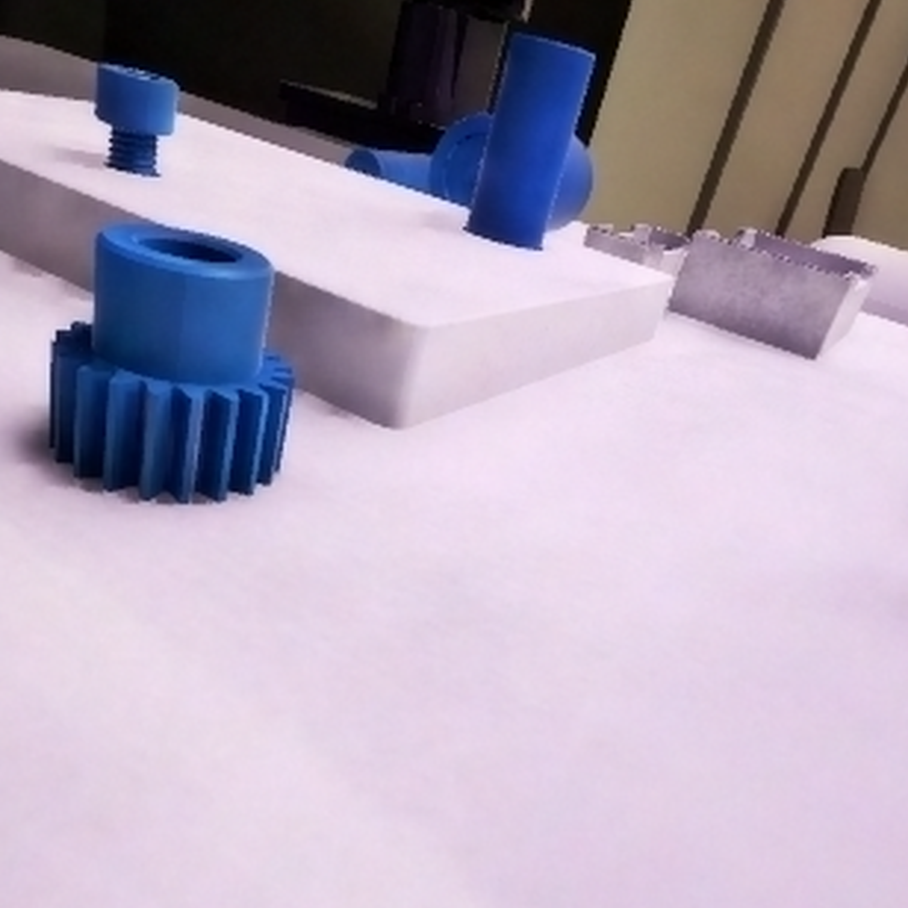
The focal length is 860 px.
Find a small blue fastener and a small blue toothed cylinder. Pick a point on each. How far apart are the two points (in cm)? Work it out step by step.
Small blue fastener: pixel (151, 110), depth ≈ 13.8 cm
Small blue toothed cylinder: pixel (198, 393), depth ≈ 7.5 cm
Gap across the image ≈ 6.1 cm
Depth gap = 13.8 - 7.5 = 6.3 cm
Distance = √(gap across the image² + depth gap²) = √(6.1² + 6.3²) = 8.8 cm
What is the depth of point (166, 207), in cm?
12.5
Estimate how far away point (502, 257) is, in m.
0.15
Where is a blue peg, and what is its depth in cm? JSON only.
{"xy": [526, 95], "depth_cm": 15.8}
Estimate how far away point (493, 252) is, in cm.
15.8
